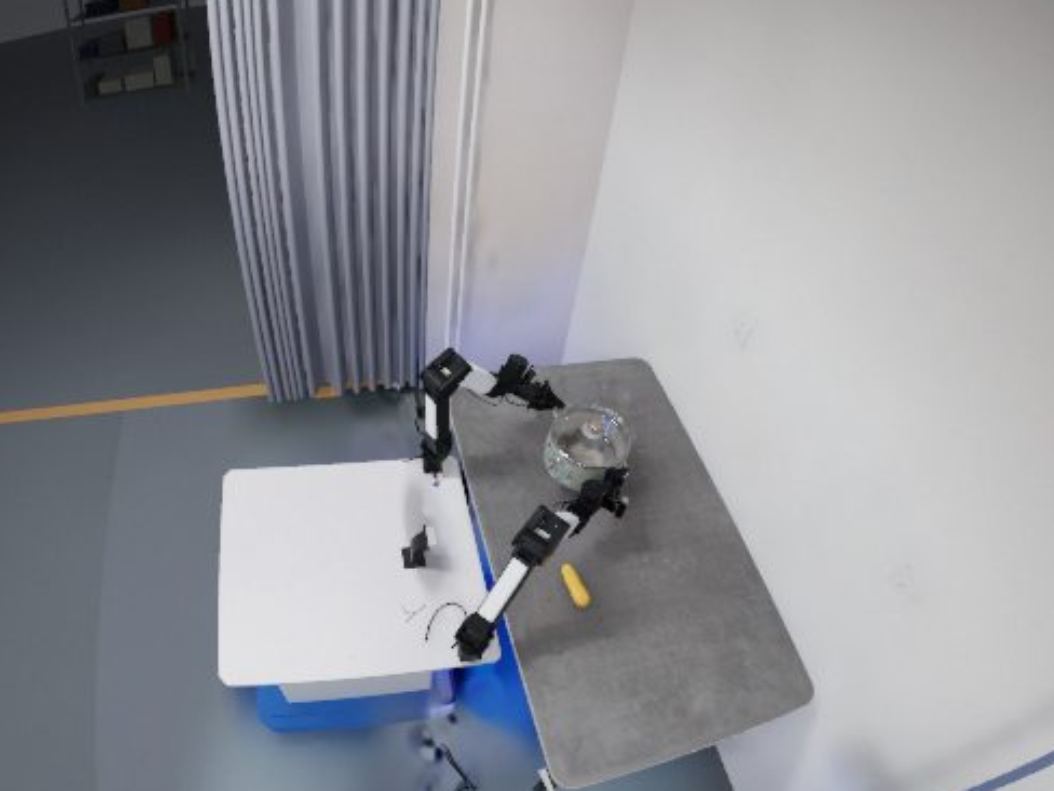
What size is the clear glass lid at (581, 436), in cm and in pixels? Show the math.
Actual size ≈ 22.8 cm
Endpoints: (553, 436), (630, 436)
Size in the image = 630 - 553 = 77 px
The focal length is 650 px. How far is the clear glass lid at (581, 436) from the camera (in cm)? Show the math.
Distance from the camera = focal length * actual size / size in the image = 650 * 22.8 / 77 = 192.5 cm
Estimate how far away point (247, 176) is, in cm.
223.1
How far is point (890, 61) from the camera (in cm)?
108.9
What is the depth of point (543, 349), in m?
3.241
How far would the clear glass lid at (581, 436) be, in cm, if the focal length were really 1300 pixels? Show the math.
Distance from the camera = focal length * actual size / size in the image = 1300 * 22.8 / 77 = 384.9 cm
